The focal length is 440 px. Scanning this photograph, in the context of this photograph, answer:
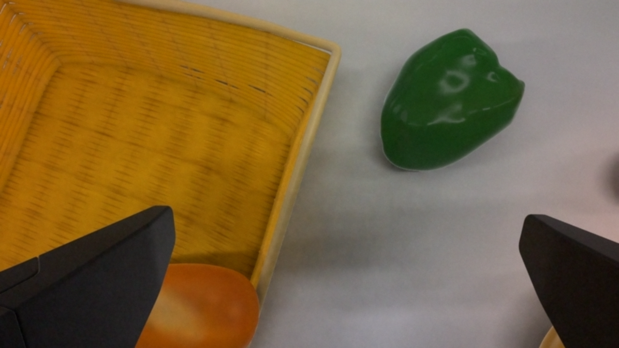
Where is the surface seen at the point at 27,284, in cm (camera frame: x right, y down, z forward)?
(-4.2, 1.7, 6.6)

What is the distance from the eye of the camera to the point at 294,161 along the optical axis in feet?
0.97

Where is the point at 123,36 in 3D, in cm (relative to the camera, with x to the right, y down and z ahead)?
(-15.3, -11.3, 36.0)

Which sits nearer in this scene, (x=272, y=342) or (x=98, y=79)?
(x=272, y=342)

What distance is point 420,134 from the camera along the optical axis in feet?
0.89

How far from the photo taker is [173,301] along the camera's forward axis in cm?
26.3

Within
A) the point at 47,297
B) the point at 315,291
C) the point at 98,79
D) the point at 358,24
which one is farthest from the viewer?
the point at 98,79

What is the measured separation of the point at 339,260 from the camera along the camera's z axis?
1.110 ft

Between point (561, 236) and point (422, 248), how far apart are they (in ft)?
0.78

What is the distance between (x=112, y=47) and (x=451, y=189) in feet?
1.01

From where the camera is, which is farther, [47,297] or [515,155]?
[515,155]

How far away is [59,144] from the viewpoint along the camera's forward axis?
0.40 meters

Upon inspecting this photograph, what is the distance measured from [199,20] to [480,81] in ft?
0.63

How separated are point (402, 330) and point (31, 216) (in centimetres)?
33.7

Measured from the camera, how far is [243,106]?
36.3 centimetres

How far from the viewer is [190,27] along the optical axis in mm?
318

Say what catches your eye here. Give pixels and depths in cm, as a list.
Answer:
- green pepper (432, 129): 26.8 cm

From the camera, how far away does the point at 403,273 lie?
0.33 m
